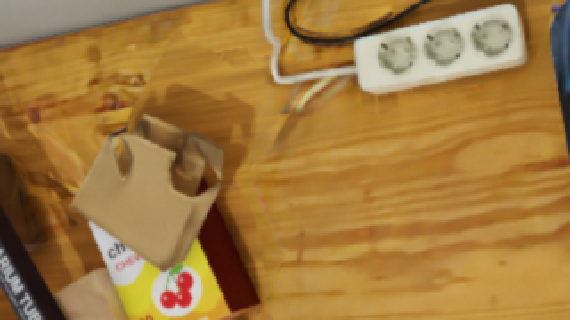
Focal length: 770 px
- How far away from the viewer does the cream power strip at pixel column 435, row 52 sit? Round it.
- about 72 cm
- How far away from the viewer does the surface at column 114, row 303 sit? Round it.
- about 79 cm
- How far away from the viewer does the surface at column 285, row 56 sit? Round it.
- about 81 cm
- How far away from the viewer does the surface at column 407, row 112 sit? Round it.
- about 75 cm
